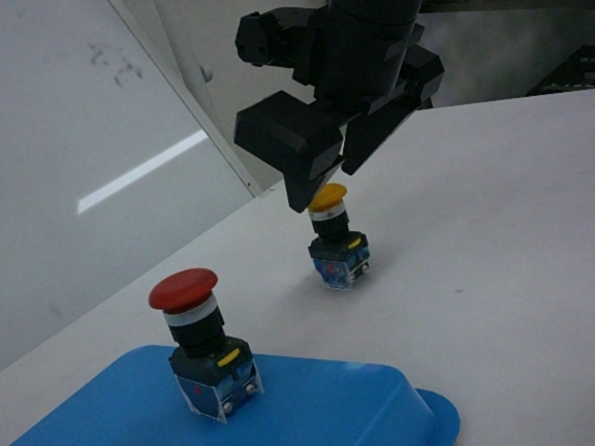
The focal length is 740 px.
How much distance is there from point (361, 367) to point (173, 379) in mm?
128

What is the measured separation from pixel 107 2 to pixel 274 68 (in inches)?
25.80

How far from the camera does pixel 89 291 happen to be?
2.391 ft

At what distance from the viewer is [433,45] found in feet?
6.63

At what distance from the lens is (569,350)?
434 mm

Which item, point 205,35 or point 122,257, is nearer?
point 122,257

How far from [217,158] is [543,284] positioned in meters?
0.48

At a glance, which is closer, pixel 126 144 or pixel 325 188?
pixel 325 188

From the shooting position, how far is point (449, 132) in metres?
0.91

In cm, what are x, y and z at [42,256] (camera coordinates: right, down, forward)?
(-24.8, 3.3, 71.4)

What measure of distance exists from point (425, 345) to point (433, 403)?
2.70 inches

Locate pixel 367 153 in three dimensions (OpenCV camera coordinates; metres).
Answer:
(0.055, -0.055, 0.579)

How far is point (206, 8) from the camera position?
1372 millimetres

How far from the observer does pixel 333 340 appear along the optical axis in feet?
1.72

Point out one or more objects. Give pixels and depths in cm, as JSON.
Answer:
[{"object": "yellow button", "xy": [345, 263], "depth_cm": 57.8}, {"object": "red button", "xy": [197, 317], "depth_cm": 38.9}]

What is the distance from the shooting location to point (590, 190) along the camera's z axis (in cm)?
63.0

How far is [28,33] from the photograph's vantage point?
80.4 cm

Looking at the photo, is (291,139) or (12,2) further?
(12,2)
